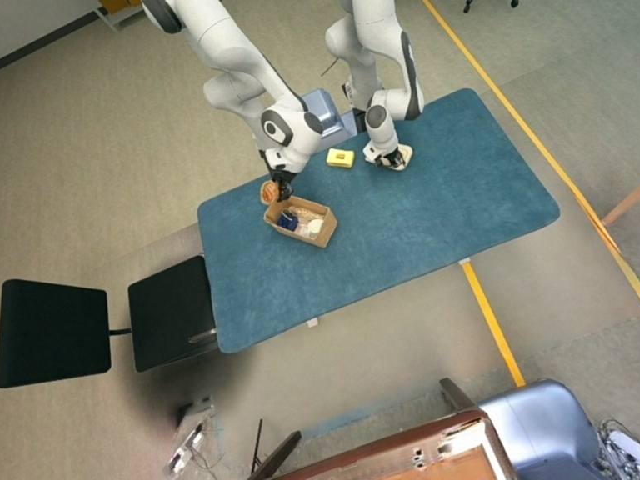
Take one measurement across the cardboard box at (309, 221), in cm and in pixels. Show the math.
Actual size ≈ 27.9 cm
Opposite edges: (268, 207), (334, 230)
Size in the image = sqrt((334 - 268)^2 + (230 - 207)^2) = 70 px
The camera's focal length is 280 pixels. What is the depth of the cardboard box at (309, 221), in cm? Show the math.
Depth = focal length * actual size / size in the image = 280 * 27.9 / 70 = 111.6 cm
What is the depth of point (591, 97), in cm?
193.5
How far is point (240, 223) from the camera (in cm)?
128.5
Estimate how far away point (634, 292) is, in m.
1.552
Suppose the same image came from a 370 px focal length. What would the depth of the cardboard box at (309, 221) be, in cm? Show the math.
Depth = focal length * actual size / size in the image = 370 * 27.9 / 70 = 147.5 cm
